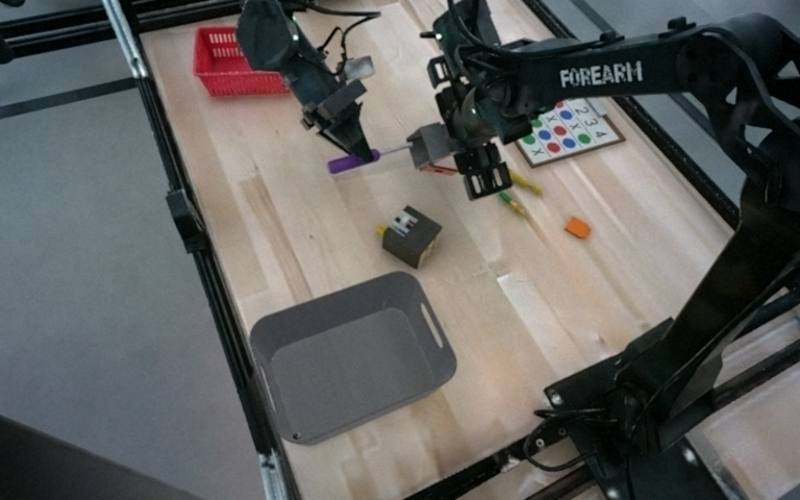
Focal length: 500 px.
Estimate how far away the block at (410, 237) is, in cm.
66.7
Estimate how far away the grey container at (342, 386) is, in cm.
53.2
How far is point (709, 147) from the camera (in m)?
2.02
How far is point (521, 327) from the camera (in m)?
0.64
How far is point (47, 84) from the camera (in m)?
1.87
